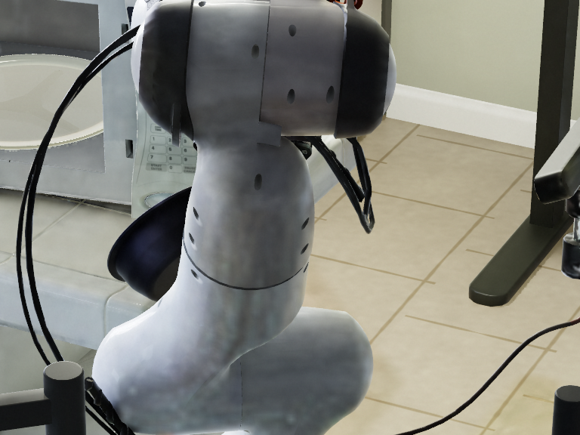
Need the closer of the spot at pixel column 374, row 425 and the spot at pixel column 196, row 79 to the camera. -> The spot at pixel column 196, row 79
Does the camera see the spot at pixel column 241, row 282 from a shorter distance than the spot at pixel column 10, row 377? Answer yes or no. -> Yes
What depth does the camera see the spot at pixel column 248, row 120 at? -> 1.91 metres
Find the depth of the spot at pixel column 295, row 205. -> 1.91 metres
